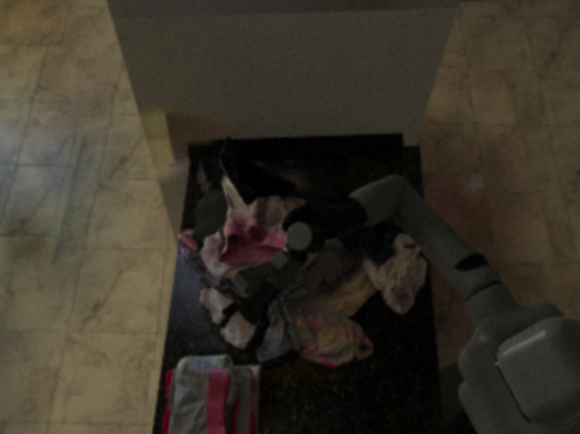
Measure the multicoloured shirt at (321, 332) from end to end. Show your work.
True size ≈ 16.0 cm
Edges: (298, 338), (359, 325)
Size in pixels = √((359 − 298)² + (338 − 325)²) = 62 px
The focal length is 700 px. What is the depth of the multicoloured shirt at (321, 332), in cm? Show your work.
Distance = focal length × true size / size in pixels = 700 × 16.0 / 62 = 180.6 cm
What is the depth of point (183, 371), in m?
1.659
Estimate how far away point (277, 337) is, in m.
1.744
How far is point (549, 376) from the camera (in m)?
1.147
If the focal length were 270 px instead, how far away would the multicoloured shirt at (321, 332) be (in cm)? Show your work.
Distance = focal length × true size / size in pixels = 270 × 16.0 / 62 = 69.7 cm
